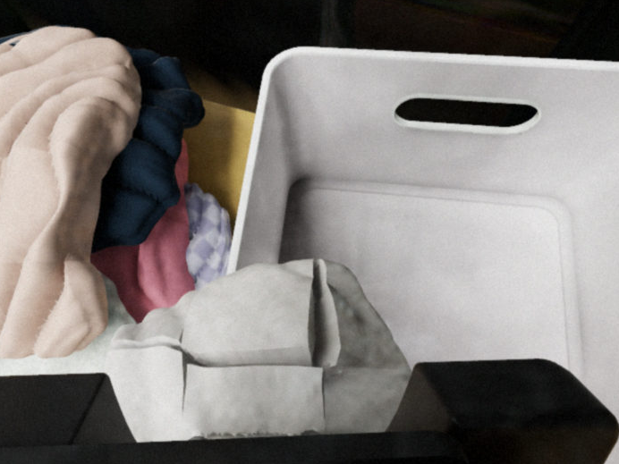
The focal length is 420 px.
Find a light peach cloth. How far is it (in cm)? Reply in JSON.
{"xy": [40, 135], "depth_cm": 27.0}
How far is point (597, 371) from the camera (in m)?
0.339
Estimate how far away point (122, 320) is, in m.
0.308
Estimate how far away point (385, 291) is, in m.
0.385
